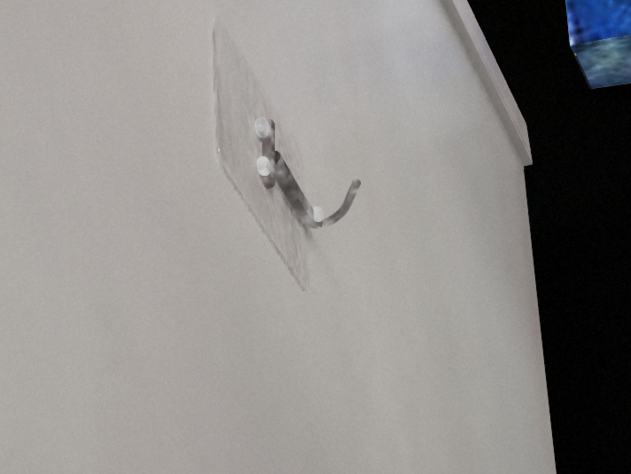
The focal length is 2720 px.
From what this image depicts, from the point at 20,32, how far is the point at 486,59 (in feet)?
1.466

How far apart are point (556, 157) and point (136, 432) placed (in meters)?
0.555

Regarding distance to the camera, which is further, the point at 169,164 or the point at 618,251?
the point at 618,251

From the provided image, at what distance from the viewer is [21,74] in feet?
1.502

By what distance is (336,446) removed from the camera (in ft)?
2.016

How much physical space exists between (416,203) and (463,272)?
5.3cm

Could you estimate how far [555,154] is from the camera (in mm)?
1018

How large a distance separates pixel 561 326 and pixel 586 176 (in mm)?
61

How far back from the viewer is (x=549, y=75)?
103.4 centimetres

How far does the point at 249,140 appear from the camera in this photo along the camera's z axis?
0.591 m

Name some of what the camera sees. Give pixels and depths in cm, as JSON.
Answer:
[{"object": "hook", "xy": [263, 167], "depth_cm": 59.2}]

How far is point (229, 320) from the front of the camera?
0.551 meters

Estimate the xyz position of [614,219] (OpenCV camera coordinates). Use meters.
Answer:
(0.110, -0.006, 0.997)

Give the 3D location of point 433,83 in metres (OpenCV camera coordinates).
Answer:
(0.035, -0.046, 0.815)

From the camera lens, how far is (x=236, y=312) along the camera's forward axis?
1.825 feet

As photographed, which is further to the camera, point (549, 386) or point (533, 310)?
point (549, 386)

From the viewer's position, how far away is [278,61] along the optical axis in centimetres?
63.3

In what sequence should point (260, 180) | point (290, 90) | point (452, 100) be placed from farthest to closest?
point (452, 100) → point (290, 90) → point (260, 180)
